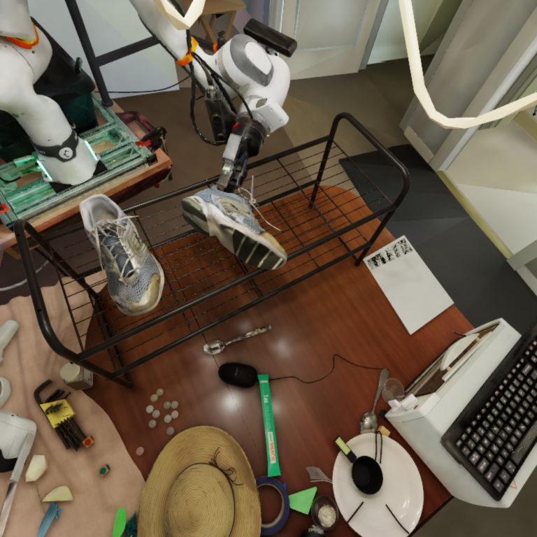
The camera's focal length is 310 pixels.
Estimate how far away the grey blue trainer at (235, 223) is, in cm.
68.0
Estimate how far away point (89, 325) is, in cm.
90.6
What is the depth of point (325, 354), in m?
0.92
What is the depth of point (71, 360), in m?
0.54
